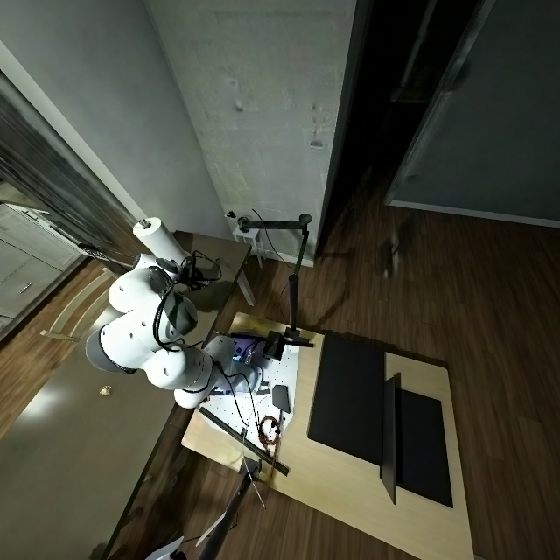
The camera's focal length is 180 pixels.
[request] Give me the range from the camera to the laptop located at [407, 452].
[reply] 0.786 m
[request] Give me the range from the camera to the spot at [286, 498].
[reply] 1.251 m
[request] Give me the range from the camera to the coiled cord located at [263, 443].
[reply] 0.826 m
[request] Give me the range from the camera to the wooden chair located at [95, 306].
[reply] 1.178 m
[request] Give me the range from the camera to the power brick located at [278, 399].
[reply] 0.892 m
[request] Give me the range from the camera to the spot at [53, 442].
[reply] 0.744 m
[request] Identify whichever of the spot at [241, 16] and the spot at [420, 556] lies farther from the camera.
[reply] the spot at [241, 16]
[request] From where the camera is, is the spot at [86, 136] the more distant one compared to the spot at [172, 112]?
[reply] no
